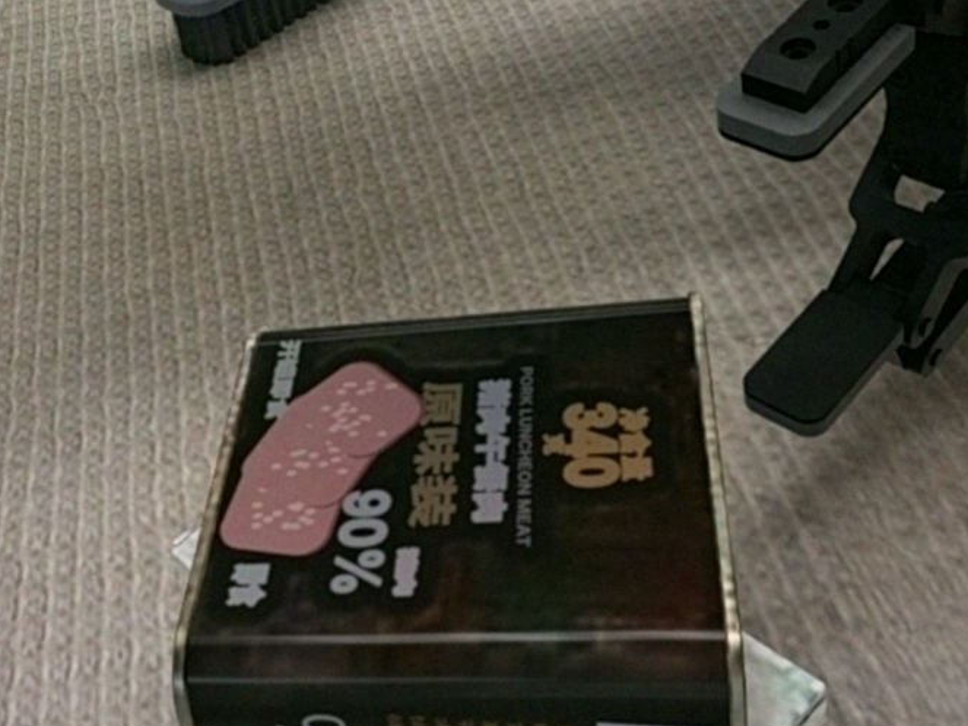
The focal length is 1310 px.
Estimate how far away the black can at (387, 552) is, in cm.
22.4
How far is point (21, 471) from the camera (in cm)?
39.9
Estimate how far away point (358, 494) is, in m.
0.235
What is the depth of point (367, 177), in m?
0.482
